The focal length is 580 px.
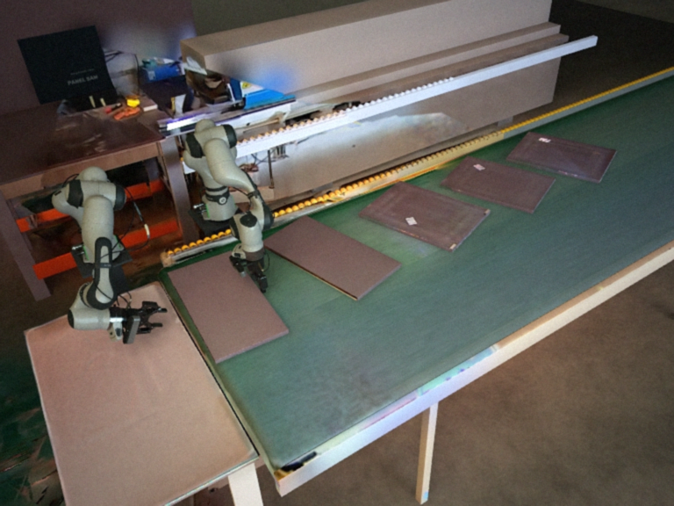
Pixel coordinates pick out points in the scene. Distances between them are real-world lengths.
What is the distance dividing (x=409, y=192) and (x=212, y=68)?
1.635 metres

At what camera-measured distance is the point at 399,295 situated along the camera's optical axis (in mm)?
2413

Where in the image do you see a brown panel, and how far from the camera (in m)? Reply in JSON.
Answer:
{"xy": [234, 313], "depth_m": 2.333}

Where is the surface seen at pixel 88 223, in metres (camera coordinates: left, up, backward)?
(0.910, 0.107, -2.105)

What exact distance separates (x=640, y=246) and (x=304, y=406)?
1.716m

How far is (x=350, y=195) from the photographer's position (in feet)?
9.974

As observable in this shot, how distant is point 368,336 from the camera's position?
2.229 meters

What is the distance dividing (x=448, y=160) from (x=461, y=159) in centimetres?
7.2

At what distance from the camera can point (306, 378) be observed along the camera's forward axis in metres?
2.076

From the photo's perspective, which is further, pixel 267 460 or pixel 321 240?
pixel 321 240

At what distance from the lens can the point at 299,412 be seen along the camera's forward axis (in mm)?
1958

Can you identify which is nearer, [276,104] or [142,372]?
[142,372]

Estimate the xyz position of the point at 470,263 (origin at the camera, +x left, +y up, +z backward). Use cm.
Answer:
(-59.7, -4.5, -256.8)

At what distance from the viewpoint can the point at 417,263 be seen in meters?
2.577

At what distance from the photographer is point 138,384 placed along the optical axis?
2143 millimetres

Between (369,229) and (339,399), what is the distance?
3.374 ft

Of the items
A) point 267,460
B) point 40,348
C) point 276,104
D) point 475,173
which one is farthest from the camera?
point 276,104

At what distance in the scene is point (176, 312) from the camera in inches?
99.11
